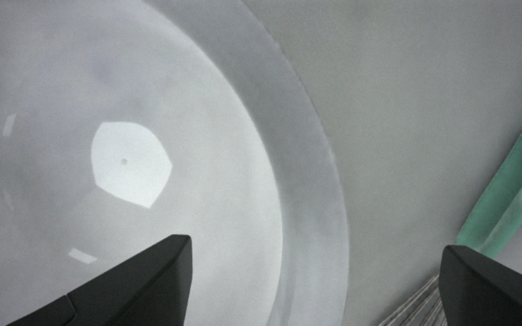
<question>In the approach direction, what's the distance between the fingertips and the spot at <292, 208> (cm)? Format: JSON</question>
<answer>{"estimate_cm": 4.1}</answer>
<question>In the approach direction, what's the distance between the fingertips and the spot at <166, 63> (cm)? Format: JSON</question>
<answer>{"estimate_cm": 15.5}</answer>
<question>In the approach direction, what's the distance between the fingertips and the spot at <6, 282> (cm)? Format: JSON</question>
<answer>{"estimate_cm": 12.3}</answer>
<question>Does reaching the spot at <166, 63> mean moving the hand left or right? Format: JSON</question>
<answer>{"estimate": "left"}</answer>
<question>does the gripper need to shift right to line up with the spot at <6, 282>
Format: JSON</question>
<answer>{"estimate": false}</answer>
